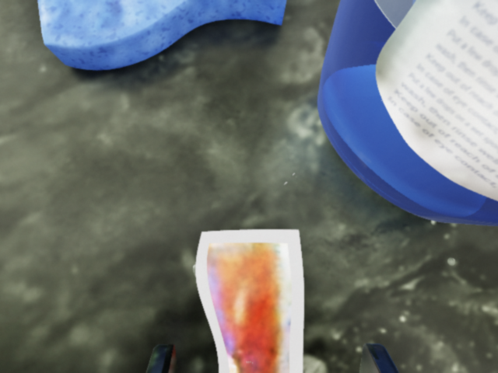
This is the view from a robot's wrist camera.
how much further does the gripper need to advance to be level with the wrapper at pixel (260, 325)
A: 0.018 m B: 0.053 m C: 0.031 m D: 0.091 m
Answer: A
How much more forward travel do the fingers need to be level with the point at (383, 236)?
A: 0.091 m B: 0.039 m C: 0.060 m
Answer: B
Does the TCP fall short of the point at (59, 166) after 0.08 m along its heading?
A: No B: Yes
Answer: A
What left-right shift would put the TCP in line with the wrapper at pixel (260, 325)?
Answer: 0.001 m to the left.
